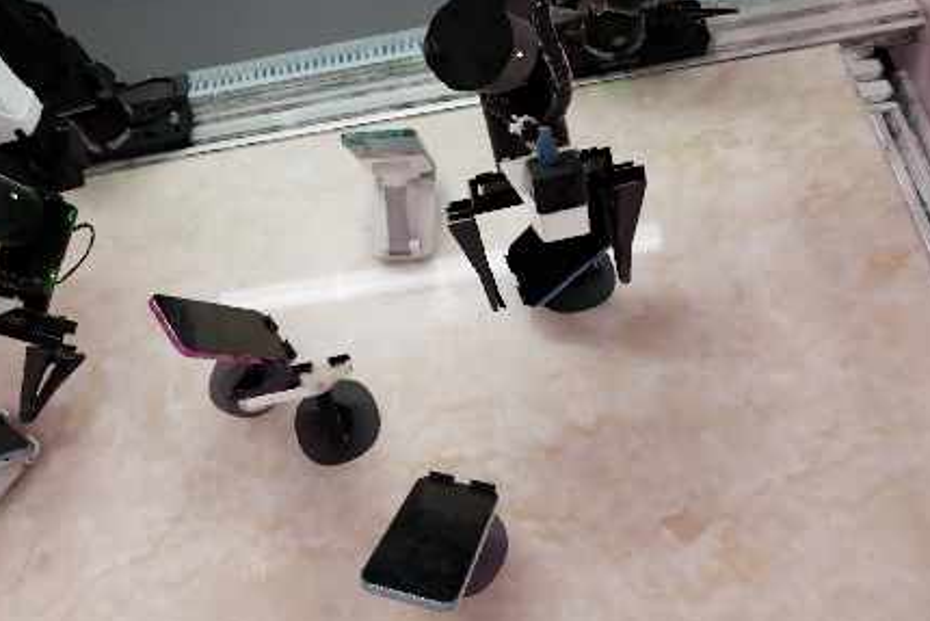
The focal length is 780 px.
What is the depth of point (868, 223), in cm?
74.3
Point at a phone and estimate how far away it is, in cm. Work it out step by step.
Location: (427, 570)
Edge pixels: (389, 524), (477, 560)
Apparent size = sqrt((477 - 389)**2 + (560 - 524)**2) = 95 px
Real size ~ 7.4 cm
Distance from the camera = focal length * real size / apparent size = 780 * 7.4 / 95 = 60.8 cm
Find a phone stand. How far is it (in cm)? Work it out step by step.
Location: (325, 442)
Edge pixels: (300, 443), (375, 404)
Apparent size = sqrt((375 - 300)**2 + (443 - 404)**2) = 85 px
Real size ~ 8.2 cm
Distance from the camera = focal length * real size / apparent size = 780 * 8.2 / 85 = 75.2 cm
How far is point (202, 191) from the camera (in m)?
0.922
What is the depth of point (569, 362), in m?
0.742
